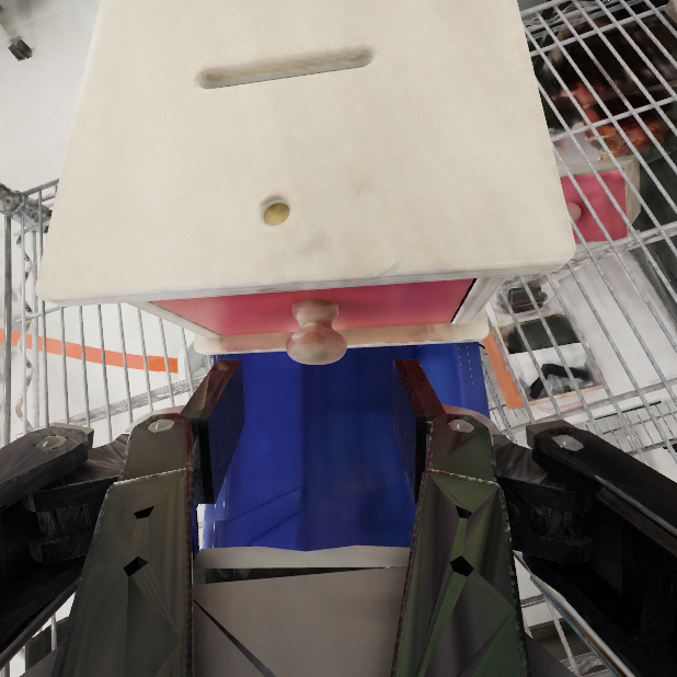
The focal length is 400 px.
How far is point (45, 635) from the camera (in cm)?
32.5
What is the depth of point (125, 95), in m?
0.139
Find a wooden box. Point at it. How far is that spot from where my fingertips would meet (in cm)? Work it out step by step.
Where the fingertips would meet: at (318, 387), depth ≈ 13.1 cm
Wooden box: at (310, 170), depth ≈ 11.7 cm
Ahead = object depth - fingertip depth = 11.7 - 13.1 = -1.4 cm
Right of the fingertips ≈ -0.2 cm
Down from the fingertips ≈ -6.7 cm
Straight-line distance = √(ahead² + right² + down²) = √((-1.4)² + (-0.2)² + (-6.7)²) = 6.8 cm
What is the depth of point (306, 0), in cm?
14.0
